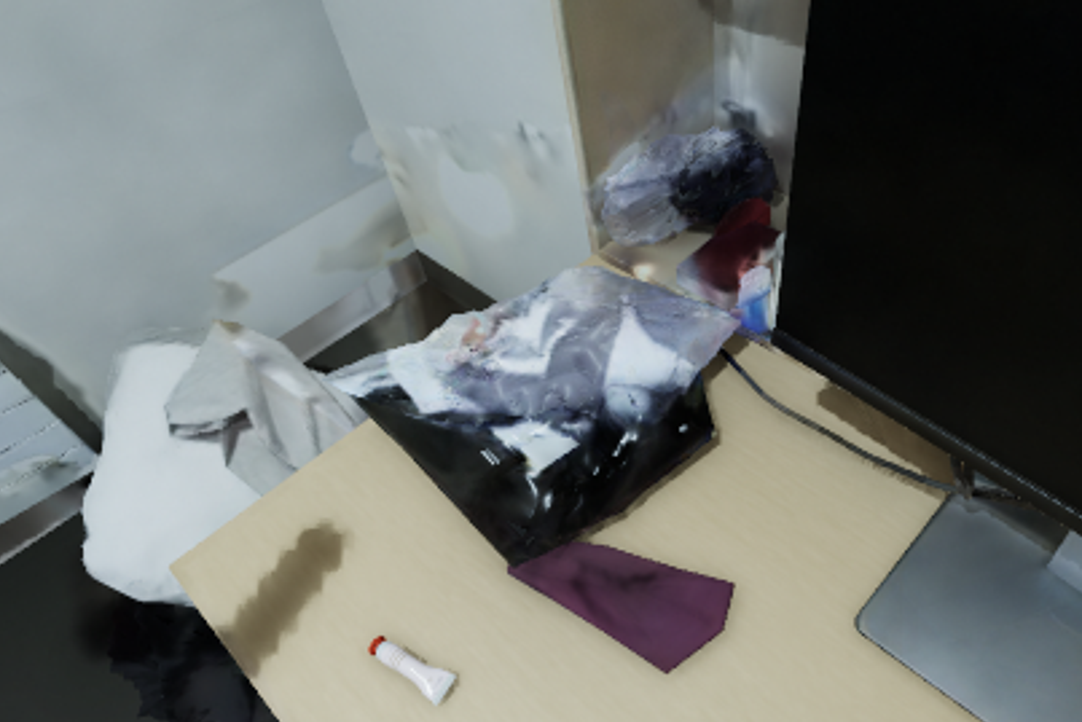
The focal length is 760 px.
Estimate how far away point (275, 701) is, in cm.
60.5
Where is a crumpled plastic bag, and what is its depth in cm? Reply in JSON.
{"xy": [565, 489], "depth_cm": 66.6}
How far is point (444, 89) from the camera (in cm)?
143.3
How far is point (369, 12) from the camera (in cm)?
145.0
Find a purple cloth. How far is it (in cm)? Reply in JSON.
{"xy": [664, 626], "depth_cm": 60.7}
